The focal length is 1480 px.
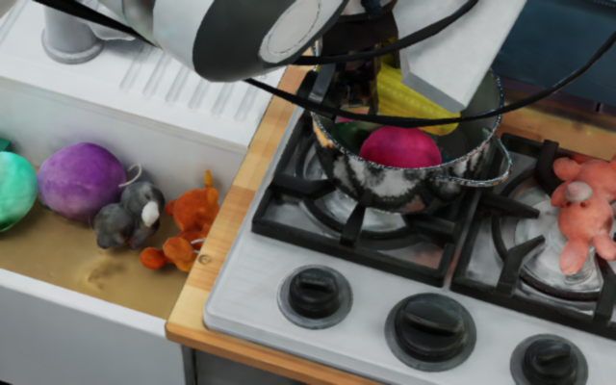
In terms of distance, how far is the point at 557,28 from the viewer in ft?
3.256

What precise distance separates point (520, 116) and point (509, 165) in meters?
0.158

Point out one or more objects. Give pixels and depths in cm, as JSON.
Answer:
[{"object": "purple toy", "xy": [81, 194], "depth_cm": 111.8}, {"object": "stove knob", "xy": [422, 331], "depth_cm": 95.4}, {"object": "grey plush toy", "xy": [139, 196], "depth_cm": 112.0}, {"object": "pink plush", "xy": [585, 189], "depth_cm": 98.8}]

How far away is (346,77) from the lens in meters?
0.942

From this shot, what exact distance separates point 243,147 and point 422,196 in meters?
0.168

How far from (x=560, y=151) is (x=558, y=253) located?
83 millimetres

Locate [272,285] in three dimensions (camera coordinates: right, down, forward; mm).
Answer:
(-24, 62, 989)

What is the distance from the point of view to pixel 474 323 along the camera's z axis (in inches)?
38.22

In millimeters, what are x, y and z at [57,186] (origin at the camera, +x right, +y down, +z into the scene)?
(-190, -5, 1119)

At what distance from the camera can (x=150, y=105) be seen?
1.099m

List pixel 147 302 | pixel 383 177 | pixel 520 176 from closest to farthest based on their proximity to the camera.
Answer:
pixel 383 177, pixel 520 176, pixel 147 302

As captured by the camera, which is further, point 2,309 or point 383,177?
point 2,309

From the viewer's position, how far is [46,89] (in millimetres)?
1108

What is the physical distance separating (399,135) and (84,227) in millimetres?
305

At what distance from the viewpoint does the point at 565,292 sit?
3.194 ft

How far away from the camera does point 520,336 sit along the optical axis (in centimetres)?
96.9

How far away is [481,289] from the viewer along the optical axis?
0.977 meters

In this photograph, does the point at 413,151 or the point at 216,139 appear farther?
the point at 216,139
